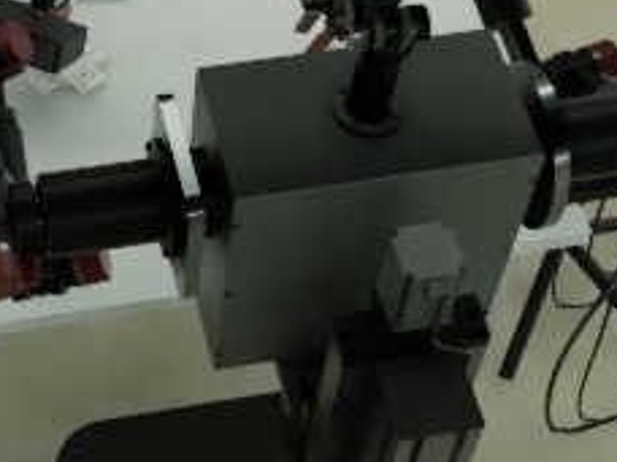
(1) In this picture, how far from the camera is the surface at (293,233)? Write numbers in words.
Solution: one hundred fifty-six centimetres
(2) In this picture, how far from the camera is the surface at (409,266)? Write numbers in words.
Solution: one hundred forty-four centimetres
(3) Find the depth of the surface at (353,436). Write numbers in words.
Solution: one hundred sixty-four centimetres
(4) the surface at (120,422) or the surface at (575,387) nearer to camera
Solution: the surface at (120,422)
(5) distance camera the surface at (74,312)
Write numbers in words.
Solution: two hundred four centimetres
